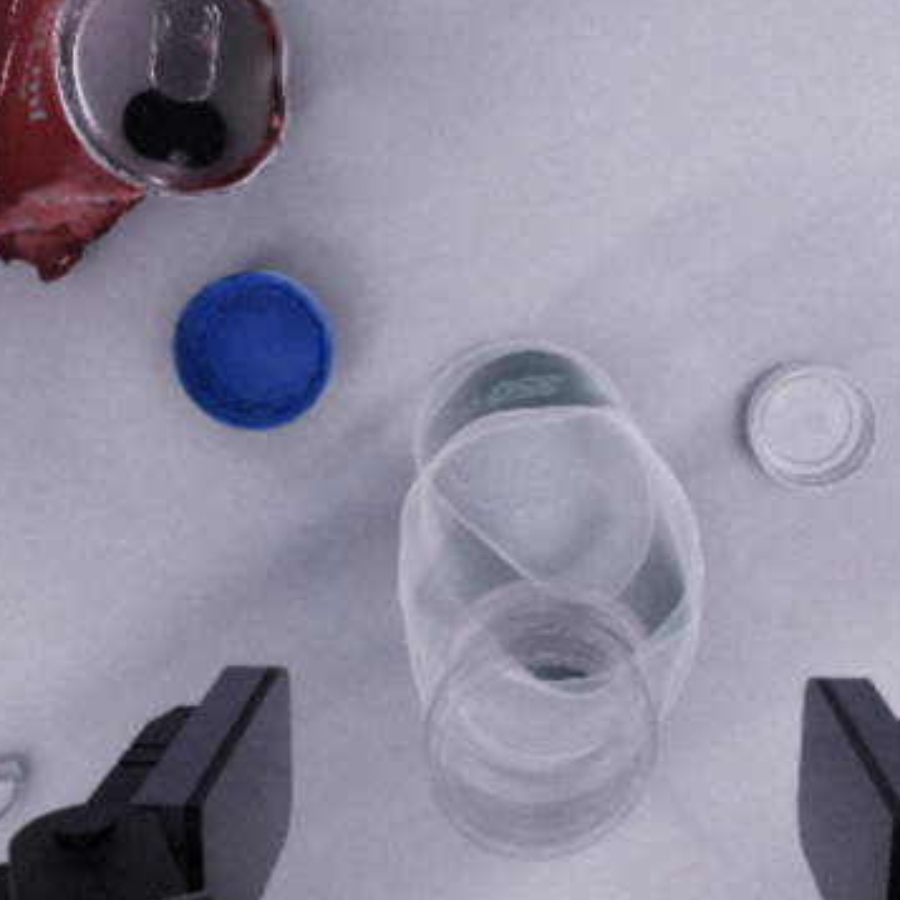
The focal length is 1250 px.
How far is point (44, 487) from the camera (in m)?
0.331
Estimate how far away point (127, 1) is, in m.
0.262
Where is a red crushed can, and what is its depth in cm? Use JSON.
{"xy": [195, 66], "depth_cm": 27.1}
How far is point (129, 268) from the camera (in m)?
0.320
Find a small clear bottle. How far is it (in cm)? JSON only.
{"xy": [545, 719], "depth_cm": 21.8}
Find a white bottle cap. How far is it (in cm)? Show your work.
Pixel: (800, 407)
Edges: (765, 378), (859, 472)
Span in the image = √((859 − 765)² + (472 − 378)²) = 133 px
Actual span ≈ 3.4 cm
Distance from the camera = focal length × actual span ÷ span in the image = 1250 × 3.4 ÷ 133 = 32.0 cm
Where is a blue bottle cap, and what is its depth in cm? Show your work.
Pixel: (238, 341)
Edges: (198, 292), (311, 405)
Span in the image = √((311 − 198)² + (405 − 292)²) = 160 px
Actual span ≈ 3.9 cm
Distance from the camera = focal length × actual span ÷ span in the image = 1250 × 3.9 ÷ 160 = 30.5 cm
